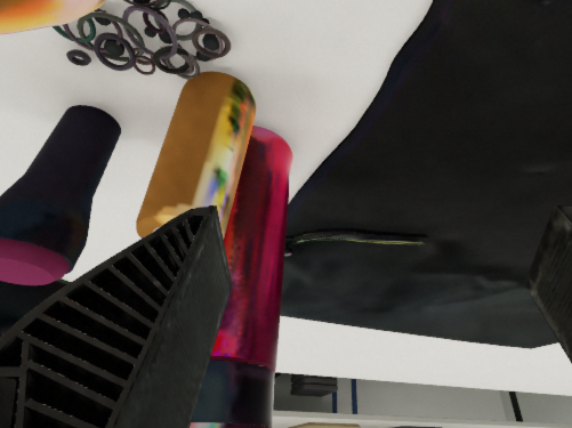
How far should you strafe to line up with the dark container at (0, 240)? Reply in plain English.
17.7 centimetres to the left or so.
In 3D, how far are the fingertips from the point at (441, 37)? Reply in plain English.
Approximately 16.0 centimetres.
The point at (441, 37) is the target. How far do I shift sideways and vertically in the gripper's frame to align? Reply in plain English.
It's 5.9 centimetres to the right and 2.3 centimetres up.
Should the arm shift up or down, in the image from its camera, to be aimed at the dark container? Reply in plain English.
Down.
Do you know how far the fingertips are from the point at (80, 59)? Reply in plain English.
22.1 centimetres, roughly.
